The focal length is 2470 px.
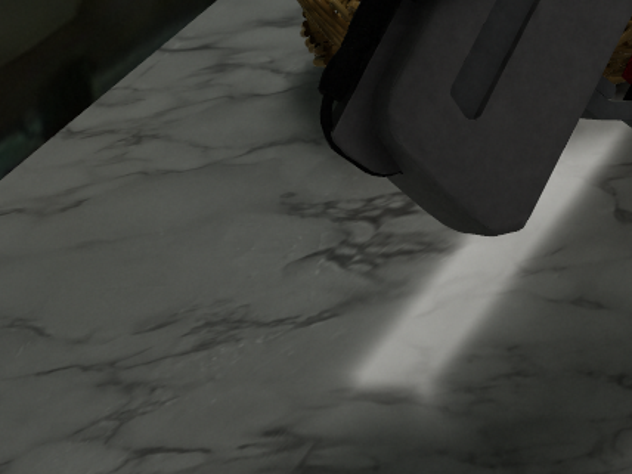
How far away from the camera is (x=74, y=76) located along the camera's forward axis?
1.620m

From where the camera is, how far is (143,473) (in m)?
0.935

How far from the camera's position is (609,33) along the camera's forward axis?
881 mm

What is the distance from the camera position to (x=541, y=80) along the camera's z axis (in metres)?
0.868

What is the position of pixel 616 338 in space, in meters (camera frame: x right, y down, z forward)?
(0.115, 0.039, 0.943)

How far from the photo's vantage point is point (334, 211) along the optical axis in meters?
1.089

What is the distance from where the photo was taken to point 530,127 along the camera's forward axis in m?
0.868

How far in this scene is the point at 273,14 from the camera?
1305mm

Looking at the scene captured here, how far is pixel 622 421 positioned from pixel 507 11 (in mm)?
155

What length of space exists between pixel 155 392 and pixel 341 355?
0.250 feet

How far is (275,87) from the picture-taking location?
1221mm

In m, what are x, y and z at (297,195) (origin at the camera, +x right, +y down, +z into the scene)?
(-0.008, -0.019, 1.111)

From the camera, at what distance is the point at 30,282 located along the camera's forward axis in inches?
43.11

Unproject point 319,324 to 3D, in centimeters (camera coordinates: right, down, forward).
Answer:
(0.2, 3.5, 100.5)

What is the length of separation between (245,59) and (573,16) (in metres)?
0.408

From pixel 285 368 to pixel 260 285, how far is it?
73 millimetres

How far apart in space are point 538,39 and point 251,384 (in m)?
0.197
